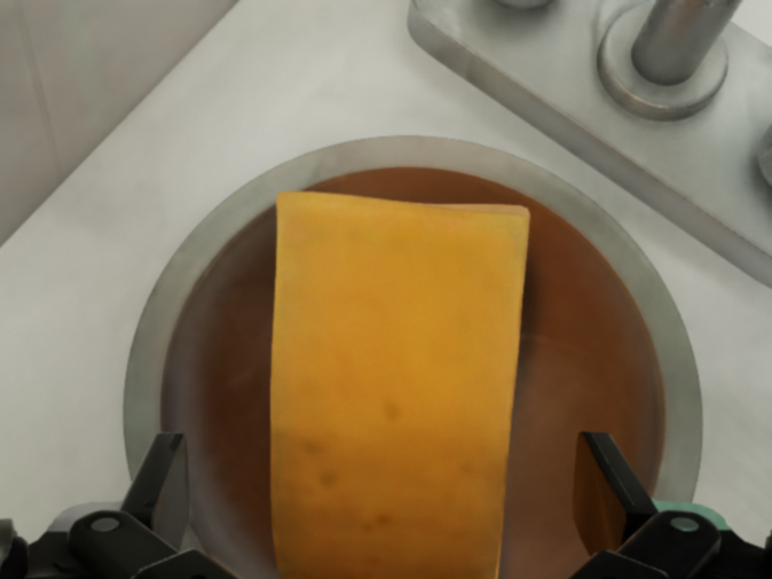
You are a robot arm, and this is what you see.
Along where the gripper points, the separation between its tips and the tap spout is 7.0 cm.
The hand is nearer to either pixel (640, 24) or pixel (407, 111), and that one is pixel (407, 111).
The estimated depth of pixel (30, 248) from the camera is 28.2 cm.
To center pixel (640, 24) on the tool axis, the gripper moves 8.0 cm right and 9.4 cm up.
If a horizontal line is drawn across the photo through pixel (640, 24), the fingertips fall below it.
